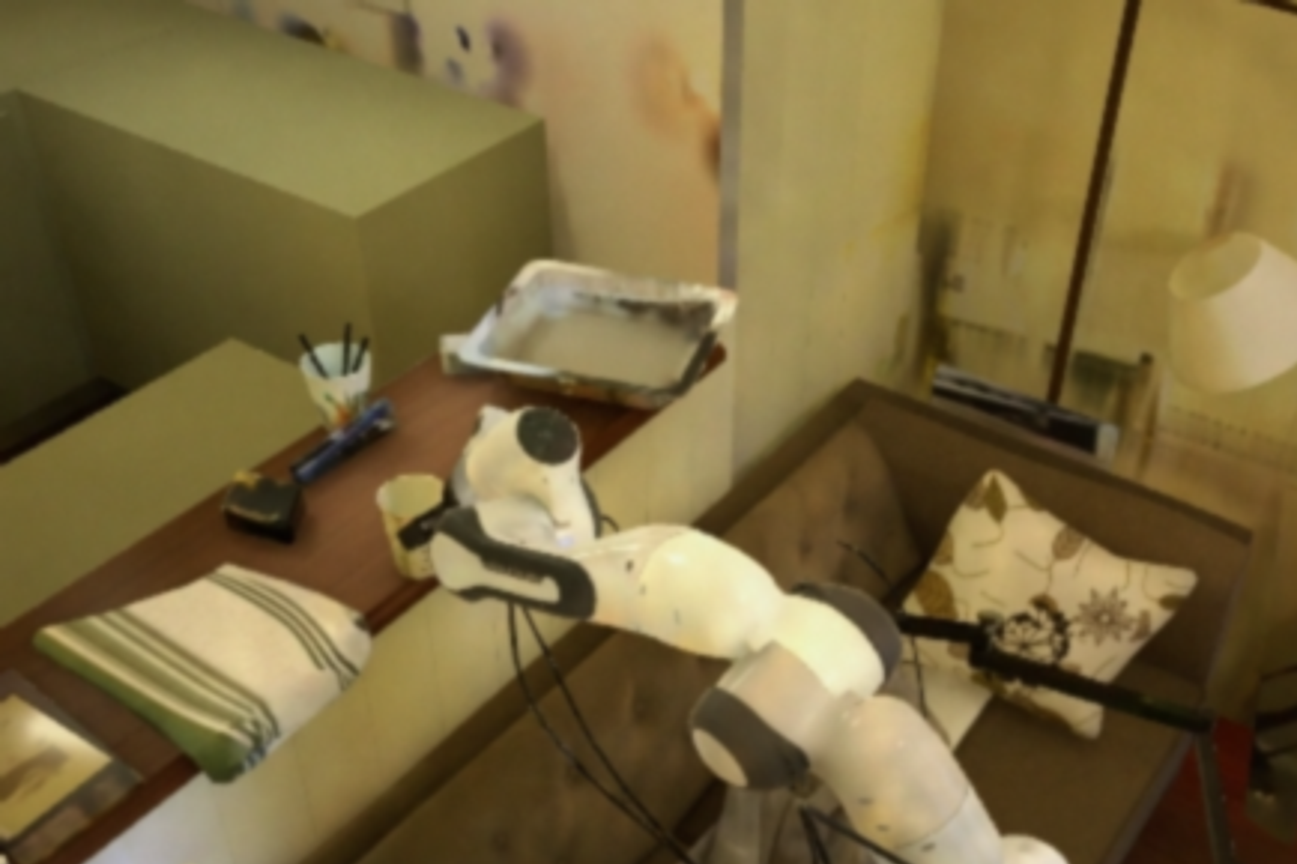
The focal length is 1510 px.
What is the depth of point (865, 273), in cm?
289.3
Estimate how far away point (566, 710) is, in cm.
228.1
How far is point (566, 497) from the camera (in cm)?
159.4
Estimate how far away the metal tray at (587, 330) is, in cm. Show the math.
Physical size ≈ 35.1 cm
Edge pixels: (487, 316), (710, 353)
Size in the image = √((710 - 487)² + (353 - 316)²) = 226 px
Distance from the camera = focal length × physical size / size in the image = 1510 × 35.1 / 226 = 234.5 cm
